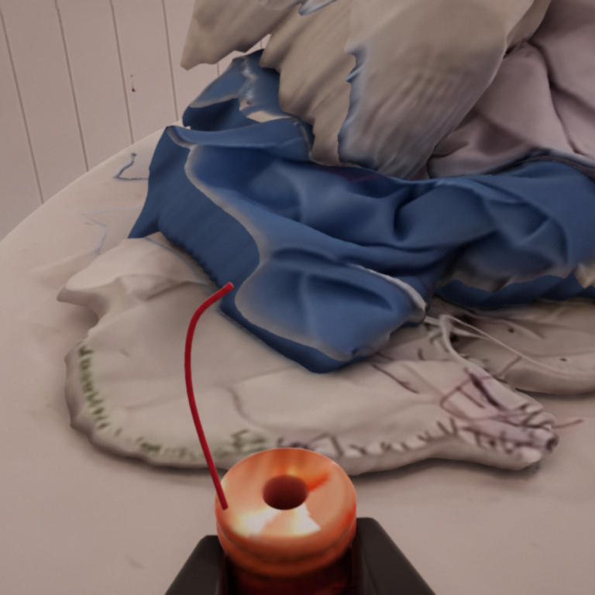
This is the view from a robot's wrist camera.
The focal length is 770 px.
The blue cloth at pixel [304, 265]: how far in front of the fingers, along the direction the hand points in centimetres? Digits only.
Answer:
13.0
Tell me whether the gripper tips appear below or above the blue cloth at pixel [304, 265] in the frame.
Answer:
below
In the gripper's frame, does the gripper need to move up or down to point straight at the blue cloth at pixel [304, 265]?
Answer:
down
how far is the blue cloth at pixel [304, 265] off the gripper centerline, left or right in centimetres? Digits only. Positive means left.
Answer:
-0.7
